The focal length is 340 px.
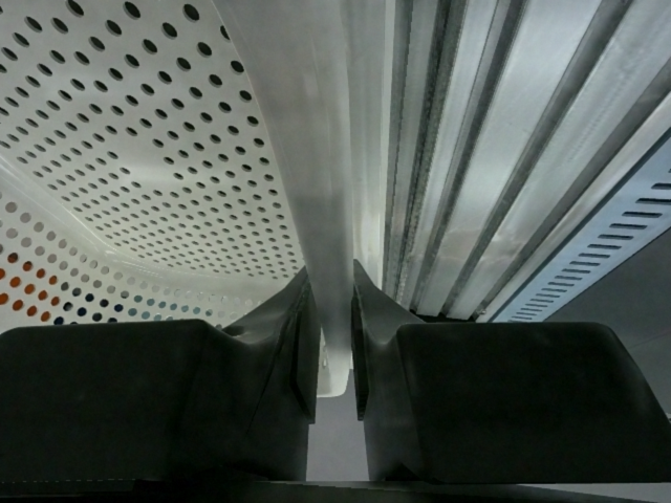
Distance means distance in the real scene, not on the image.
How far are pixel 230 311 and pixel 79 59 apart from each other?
0.218 metres

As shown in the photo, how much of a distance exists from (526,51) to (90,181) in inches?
9.30

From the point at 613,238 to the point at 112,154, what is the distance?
293mm

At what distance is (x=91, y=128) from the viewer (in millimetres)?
169

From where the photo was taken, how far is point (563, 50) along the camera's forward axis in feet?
0.380

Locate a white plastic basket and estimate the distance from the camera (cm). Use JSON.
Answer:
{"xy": [294, 63], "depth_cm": 3.4}

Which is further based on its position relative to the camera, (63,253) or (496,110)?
(63,253)

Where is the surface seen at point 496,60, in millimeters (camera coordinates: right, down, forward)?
(61, -72, 129)

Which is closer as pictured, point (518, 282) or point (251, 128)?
point (251, 128)

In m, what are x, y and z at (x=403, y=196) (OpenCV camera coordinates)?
(0.044, -0.036, 0.220)

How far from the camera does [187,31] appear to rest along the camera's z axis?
121 millimetres

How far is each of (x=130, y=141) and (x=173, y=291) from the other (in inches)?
7.04

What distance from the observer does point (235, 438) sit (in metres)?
0.041

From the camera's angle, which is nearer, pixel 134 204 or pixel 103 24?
pixel 103 24

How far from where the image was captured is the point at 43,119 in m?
0.169

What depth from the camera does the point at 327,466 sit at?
0.645 meters

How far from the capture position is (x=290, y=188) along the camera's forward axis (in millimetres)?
50

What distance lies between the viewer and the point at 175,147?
172 millimetres
